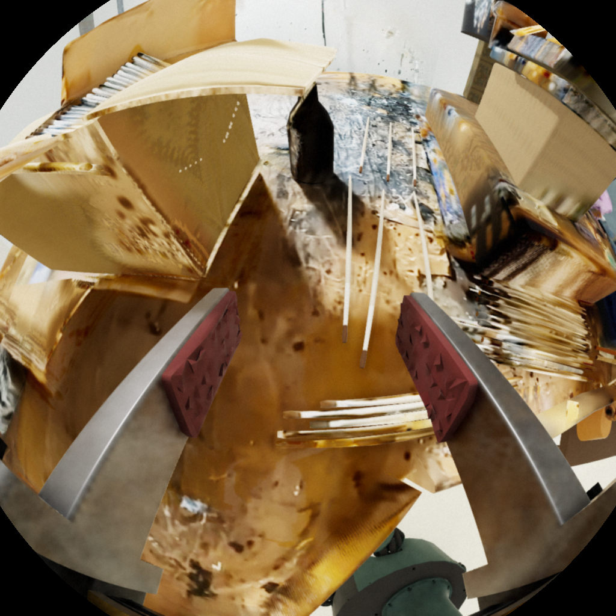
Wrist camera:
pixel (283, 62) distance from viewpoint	0.072 meters.
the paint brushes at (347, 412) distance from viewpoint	0.161 meters.
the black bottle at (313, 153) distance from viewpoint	0.230 meters.
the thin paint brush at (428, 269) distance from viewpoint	0.211 meters.
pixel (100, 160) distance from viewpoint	0.084 meters.
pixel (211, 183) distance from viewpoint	0.194 meters.
